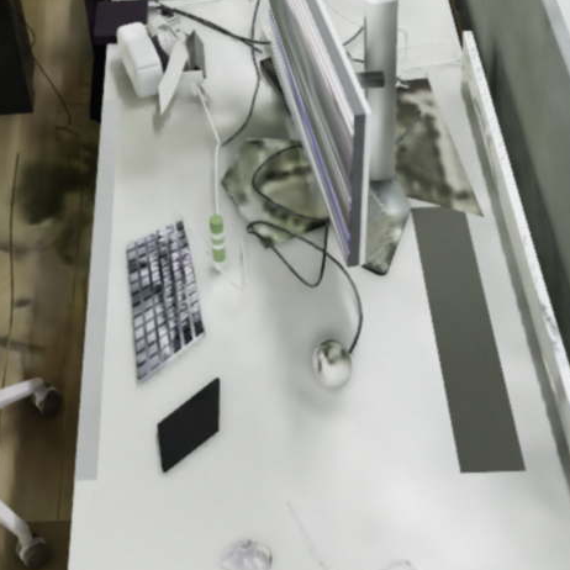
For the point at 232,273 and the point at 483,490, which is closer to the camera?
the point at 483,490

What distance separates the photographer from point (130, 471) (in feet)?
6.202

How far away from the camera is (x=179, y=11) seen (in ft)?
8.698

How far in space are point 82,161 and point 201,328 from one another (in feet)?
4.852

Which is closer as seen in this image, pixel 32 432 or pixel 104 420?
pixel 104 420

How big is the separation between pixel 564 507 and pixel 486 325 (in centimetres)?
34.7

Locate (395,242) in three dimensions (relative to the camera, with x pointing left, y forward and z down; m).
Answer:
(-0.196, 2.181, -0.078)

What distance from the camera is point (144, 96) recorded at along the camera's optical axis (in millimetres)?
2459

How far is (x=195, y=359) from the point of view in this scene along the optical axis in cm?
202.9

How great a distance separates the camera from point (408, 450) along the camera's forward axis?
1911 mm

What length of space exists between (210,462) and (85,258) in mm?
1357

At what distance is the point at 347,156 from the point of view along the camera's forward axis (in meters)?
1.833

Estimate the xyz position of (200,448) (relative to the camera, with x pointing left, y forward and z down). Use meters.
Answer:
(0.135, 1.917, 0.257)

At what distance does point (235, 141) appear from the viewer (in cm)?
237.7

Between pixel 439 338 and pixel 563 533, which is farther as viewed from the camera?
pixel 439 338

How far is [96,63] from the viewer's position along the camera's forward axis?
11.765 ft

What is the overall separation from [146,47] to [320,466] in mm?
990
